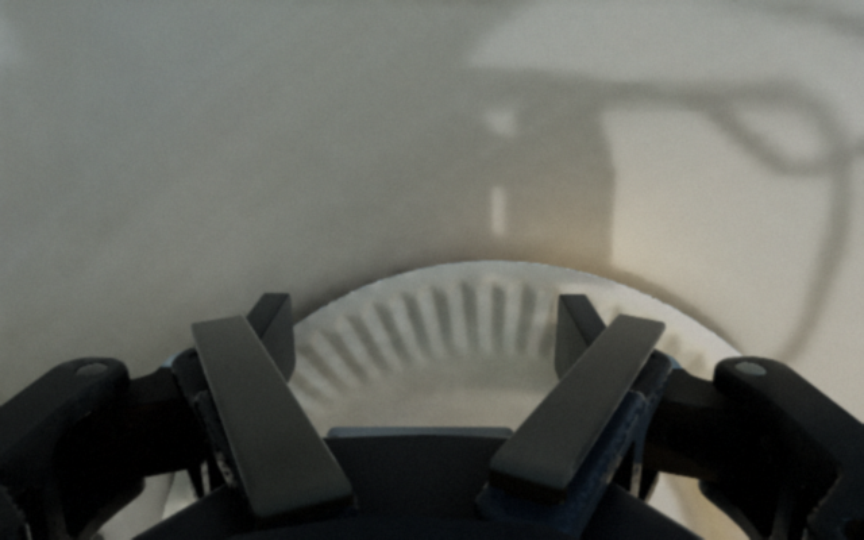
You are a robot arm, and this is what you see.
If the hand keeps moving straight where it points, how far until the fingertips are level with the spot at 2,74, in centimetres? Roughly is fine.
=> ~3 centimetres
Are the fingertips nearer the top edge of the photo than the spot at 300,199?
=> no
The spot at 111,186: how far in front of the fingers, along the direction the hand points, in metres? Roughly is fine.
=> ~0.03 metres
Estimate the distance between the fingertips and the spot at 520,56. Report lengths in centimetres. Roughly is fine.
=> ~8 centimetres
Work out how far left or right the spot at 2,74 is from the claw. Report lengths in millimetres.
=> 124 millimetres left
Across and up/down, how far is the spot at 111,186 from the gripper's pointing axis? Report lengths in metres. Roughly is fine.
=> 0.10 metres left and 0.03 metres up
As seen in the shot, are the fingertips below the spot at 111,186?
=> yes
